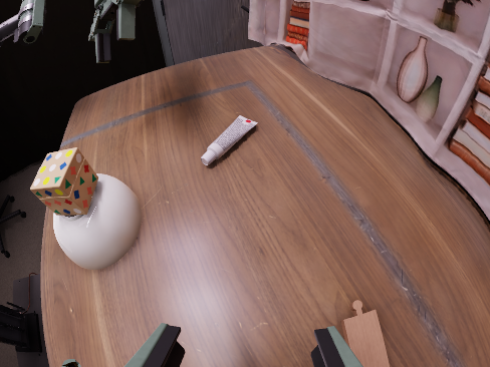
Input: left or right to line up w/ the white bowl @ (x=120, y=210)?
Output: Left
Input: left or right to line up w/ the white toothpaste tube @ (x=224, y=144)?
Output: Left
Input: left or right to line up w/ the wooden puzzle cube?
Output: Left
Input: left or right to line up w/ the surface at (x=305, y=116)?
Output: Right
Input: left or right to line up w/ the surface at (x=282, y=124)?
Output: Right
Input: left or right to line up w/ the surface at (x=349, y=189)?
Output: Right
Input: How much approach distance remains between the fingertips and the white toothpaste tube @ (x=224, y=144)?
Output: Around 229 mm
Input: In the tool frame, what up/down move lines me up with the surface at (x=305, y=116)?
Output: Up by 202 mm
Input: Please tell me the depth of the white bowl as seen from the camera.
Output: Around 251 mm
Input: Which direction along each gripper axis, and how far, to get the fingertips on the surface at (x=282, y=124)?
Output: Right by 51 mm / up by 183 mm / forward by 286 mm
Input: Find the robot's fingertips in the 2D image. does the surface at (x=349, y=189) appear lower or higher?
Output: Higher
